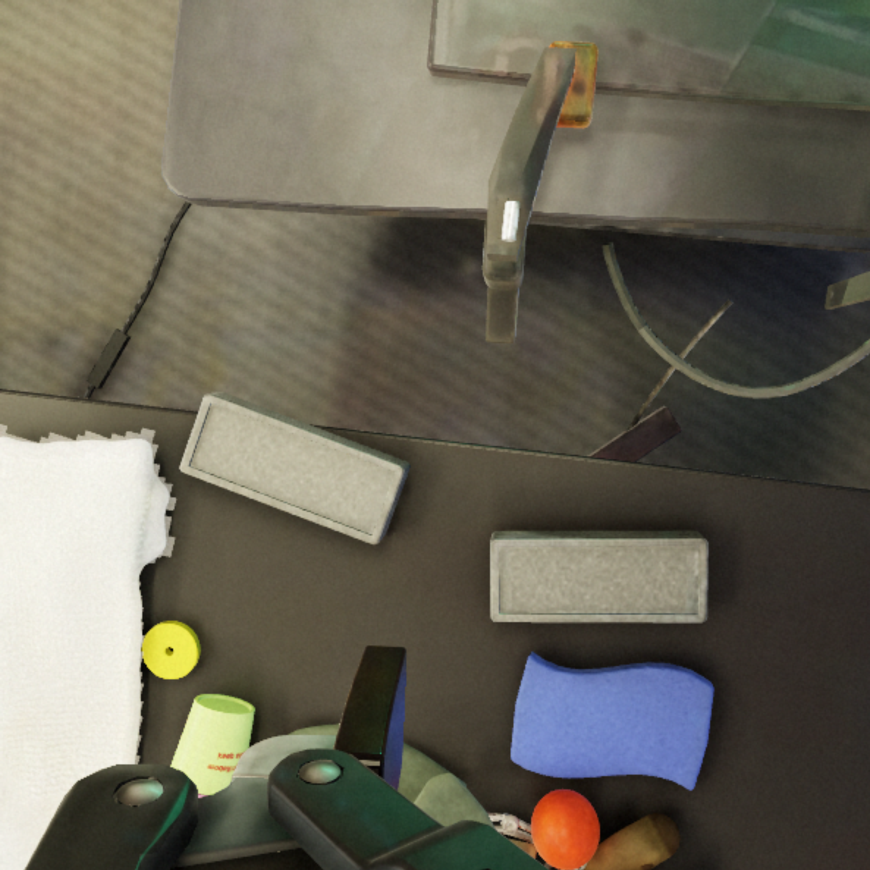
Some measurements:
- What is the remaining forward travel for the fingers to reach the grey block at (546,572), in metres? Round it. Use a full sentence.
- Along where the gripper points, the separation between its tips and the grey block at (546,572) is 0.37 metres.
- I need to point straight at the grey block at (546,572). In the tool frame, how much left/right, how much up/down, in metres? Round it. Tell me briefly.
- It's 0.01 metres right and 0.11 metres down.
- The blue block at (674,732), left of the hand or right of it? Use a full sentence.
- To grasp the blue block at (674,732), the jaws have to slide right.
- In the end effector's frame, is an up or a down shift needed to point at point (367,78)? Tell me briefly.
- Shift up.
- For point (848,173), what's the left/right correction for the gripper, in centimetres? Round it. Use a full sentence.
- The horizontal offset in the image from the tool tip to point (848,173) is 14 centimetres right.
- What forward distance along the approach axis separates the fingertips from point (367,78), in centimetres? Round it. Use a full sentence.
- To be level with point (367,78), the gripper must still advance 33 centimetres.
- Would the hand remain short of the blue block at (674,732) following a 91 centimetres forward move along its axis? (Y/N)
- N
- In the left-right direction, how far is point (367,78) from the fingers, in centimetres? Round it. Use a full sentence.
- The left/right gap between the gripper fingers and point (367,78) measures 9 centimetres left.
